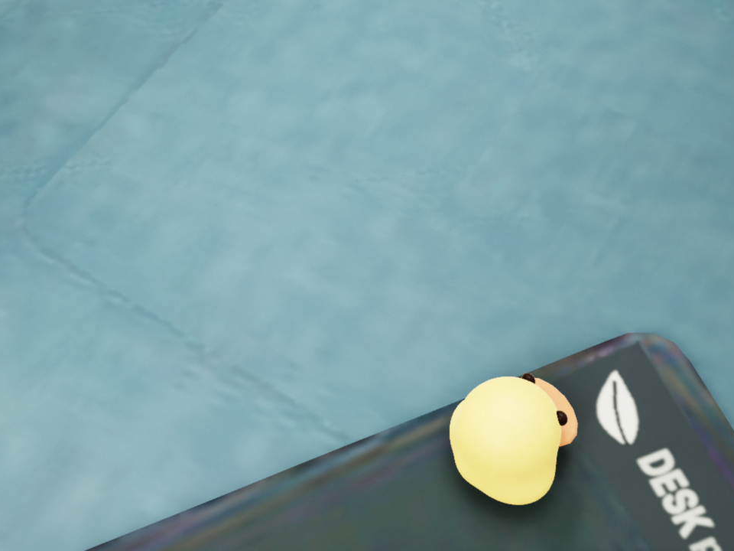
Tell me how far into the scene point (459,542) sits, measured from the camera. Give it in m. No need to be exact. Answer: Around 0.32 metres.
What distance separates the yellow chick toy at (507,446) from point (145,545)? Give it in m. No need to be exact. Answer: Approximately 0.11 metres.
How far do you reckon point (454,530) is from point (491,443)? Give it in m. No need to be exact. Answer: About 0.04 metres.
What distance is point (145,545) from the camera at? Give it in m. No need to be exact. Answer: Close to 0.32 metres.
